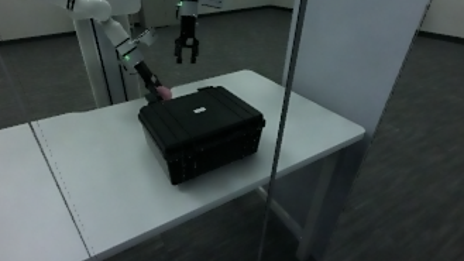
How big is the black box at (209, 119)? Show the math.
True size ~ 28.3 cm
Opposite edges: (148, 145), (248, 104)
Size in the image = sqrt((248 - 148)**2 + (145 - 104)**2) = 108 px
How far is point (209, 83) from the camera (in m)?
1.09
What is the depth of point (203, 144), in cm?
56.5
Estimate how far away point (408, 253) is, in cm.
118.3
